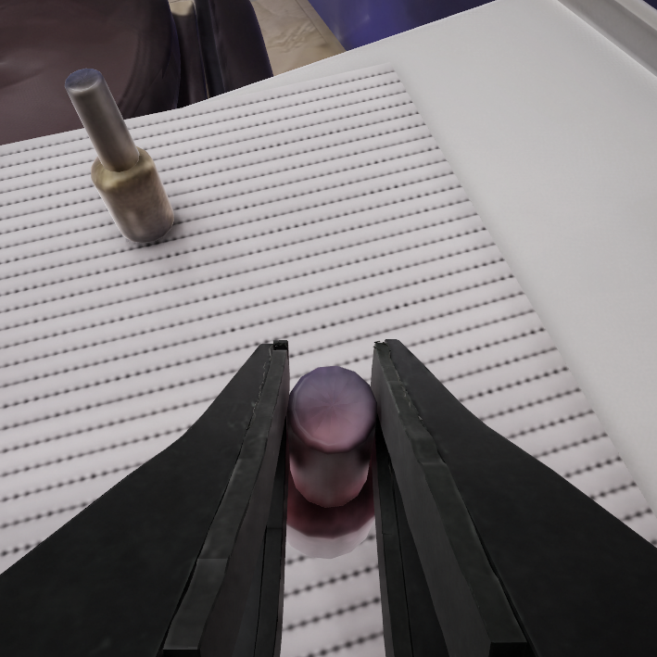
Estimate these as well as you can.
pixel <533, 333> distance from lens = 0.225 m
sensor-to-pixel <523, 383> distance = 0.214 m
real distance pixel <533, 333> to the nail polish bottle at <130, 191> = 0.178 m
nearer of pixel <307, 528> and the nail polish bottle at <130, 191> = pixel <307, 528>
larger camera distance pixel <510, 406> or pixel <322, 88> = pixel <322, 88>
